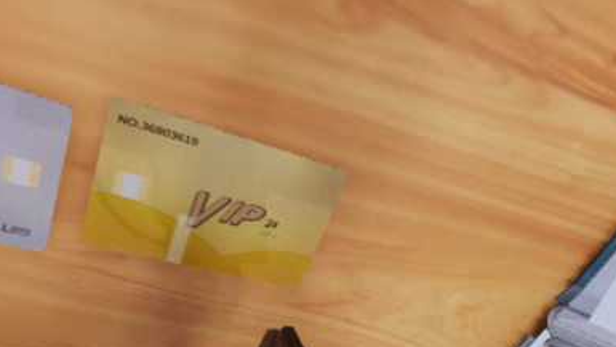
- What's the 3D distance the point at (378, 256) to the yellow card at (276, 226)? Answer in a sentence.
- The actual distance between the point at (378, 256) and the yellow card at (276, 226) is close to 4.8 centimetres.
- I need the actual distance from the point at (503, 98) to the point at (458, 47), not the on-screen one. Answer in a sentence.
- The point at (503, 98) and the point at (458, 47) sit about 2.8 centimetres from each other.
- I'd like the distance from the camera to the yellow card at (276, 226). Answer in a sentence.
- The camera is separated from the yellow card at (276, 226) by 15.6 centimetres.
